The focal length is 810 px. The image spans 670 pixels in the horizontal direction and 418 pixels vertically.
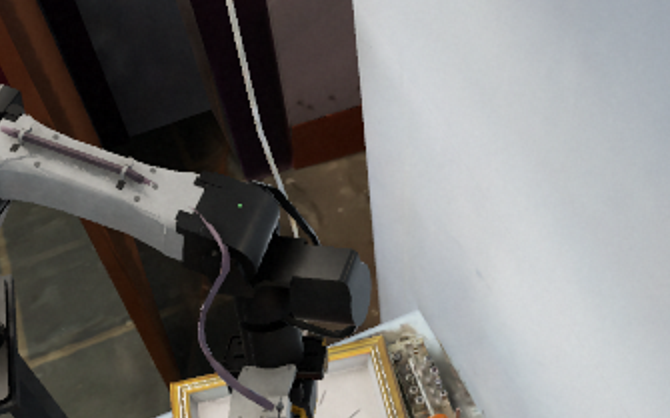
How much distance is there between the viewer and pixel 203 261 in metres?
0.668

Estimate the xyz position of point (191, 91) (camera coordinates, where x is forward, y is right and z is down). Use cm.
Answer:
(246.6, -43.4, -35.1)

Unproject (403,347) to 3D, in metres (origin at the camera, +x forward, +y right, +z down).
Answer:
(0.976, 0.083, 0.170)

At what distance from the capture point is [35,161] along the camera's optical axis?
66.8 centimetres

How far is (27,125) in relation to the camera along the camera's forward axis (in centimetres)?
67.3

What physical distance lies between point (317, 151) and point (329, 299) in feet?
5.373

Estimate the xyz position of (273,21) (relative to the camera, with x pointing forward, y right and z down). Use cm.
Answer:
(199.1, -15.0, -45.3)

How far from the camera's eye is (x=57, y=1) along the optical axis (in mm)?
2087

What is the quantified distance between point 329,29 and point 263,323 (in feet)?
4.770

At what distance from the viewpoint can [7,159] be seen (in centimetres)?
66.2

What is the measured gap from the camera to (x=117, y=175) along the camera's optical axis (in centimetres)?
67.3

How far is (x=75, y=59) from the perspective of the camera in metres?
2.215

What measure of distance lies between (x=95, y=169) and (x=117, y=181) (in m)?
0.021

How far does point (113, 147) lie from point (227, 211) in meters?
1.890

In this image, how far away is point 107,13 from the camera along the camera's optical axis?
2190mm

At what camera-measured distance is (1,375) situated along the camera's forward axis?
991 mm
